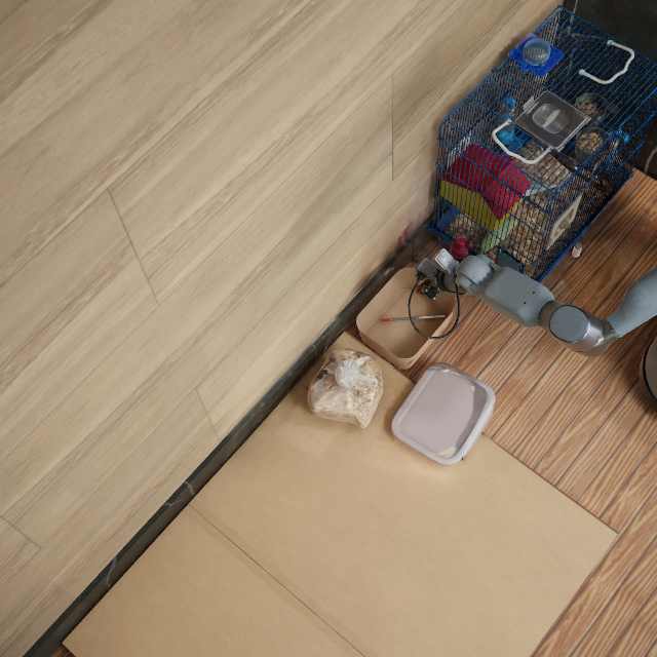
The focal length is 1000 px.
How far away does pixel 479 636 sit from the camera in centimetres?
242.7

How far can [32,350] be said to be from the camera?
65.61 inches

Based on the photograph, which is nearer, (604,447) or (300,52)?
(300,52)

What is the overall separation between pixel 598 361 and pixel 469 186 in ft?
2.08

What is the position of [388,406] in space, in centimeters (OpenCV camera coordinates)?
(16.3, 21.0, 270.2)

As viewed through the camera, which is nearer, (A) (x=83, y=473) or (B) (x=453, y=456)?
(A) (x=83, y=473)

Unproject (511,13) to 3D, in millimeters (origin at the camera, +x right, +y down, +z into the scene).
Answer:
(456, -783, 2484)

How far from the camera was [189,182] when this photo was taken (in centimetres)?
174.8

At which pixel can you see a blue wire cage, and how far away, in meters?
(546, 122), 2.437 meters

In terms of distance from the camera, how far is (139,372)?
2018 millimetres

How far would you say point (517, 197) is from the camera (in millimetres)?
2632

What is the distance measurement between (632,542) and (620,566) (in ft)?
0.23

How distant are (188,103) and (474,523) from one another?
4.633 feet

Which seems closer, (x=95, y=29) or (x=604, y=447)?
(x=95, y=29)

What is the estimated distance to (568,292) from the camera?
2.88 metres

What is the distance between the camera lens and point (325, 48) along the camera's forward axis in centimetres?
185.4

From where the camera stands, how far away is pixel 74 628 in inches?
98.93

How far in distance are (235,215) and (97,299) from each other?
1.171 feet
